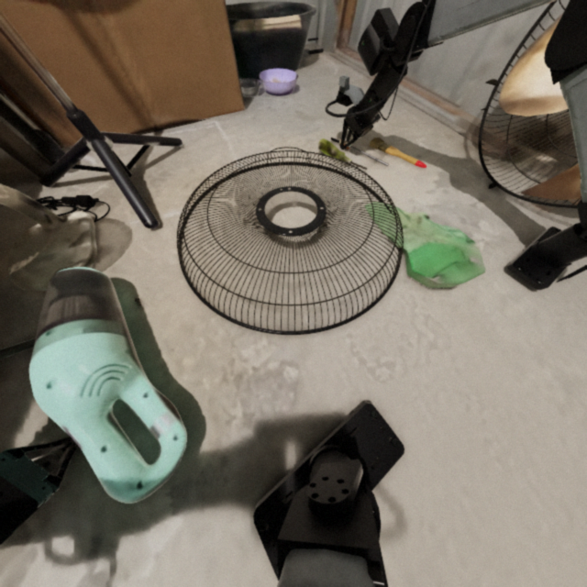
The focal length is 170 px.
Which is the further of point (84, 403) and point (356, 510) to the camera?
point (84, 403)

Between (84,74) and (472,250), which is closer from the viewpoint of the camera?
(472,250)

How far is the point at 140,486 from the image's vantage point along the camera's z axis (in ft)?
0.601

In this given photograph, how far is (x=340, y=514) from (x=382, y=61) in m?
0.778

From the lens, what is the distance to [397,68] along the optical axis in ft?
1.241

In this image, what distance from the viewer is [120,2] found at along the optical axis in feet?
1.358

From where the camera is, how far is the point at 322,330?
309mm

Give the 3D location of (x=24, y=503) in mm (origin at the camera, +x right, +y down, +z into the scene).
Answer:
(-246, 193, 155)

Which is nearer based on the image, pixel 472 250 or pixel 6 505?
pixel 6 505

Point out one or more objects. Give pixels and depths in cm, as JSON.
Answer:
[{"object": "purple bowl", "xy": [287, 79], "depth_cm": 78.1}, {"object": "tripod stand", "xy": [93, 138], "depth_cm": 38.1}, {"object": "mint handheld vacuum", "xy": [77, 389], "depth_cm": 19.9}, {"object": "crumpled green sheet", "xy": [459, 263], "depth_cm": 32.9}, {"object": "black fan cage", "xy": [315, 223], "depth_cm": 35.4}]

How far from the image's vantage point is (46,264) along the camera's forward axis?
1.127 ft

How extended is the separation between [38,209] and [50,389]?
415 millimetres

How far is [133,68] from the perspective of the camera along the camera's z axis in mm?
493

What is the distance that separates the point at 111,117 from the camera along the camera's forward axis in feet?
1.787

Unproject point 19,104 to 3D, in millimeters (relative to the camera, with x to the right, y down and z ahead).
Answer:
(-744, -514, 461)

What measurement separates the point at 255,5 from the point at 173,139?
0.956 metres

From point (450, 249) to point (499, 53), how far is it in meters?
0.774

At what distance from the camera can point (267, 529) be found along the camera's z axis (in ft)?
0.642
